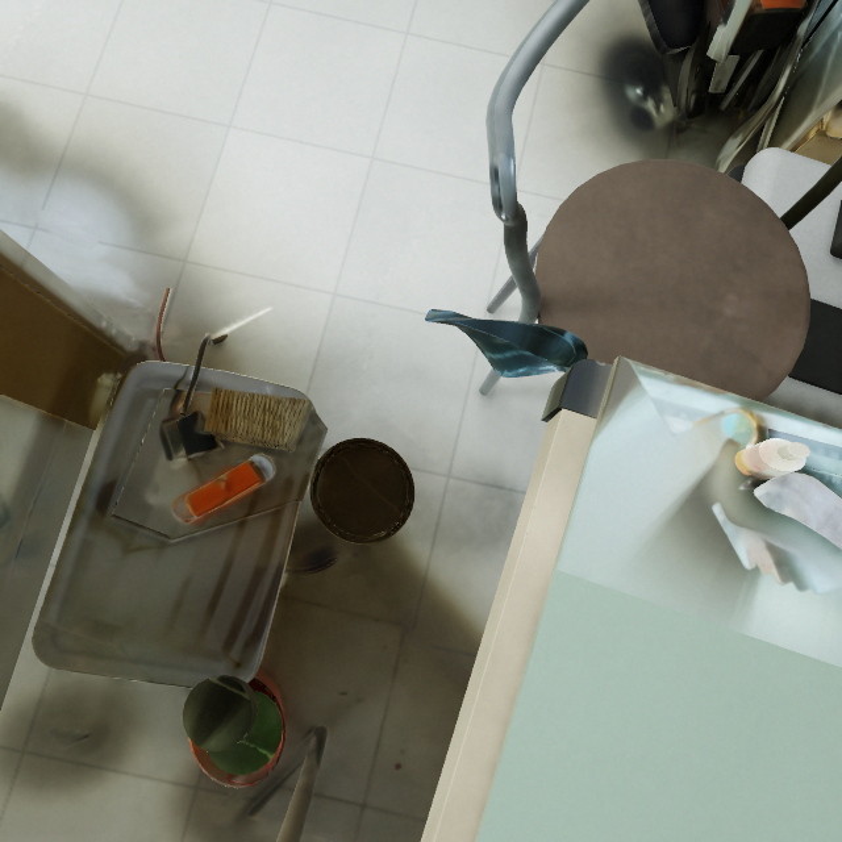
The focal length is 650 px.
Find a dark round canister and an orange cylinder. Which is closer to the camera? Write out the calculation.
Dark round canister: at (357, 470), depth ≈ 102.7 cm
Orange cylinder: at (226, 494), depth ≈ 93.1 cm
Depths: 93.1 < 102.7
Answer: orange cylinder
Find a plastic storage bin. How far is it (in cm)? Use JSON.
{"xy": [226, 604], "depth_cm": 95.5}
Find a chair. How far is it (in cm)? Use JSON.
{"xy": [718, 249], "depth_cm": 82.2}
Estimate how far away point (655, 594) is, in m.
0.40
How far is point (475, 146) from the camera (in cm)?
135.4
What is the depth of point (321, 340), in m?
1.26
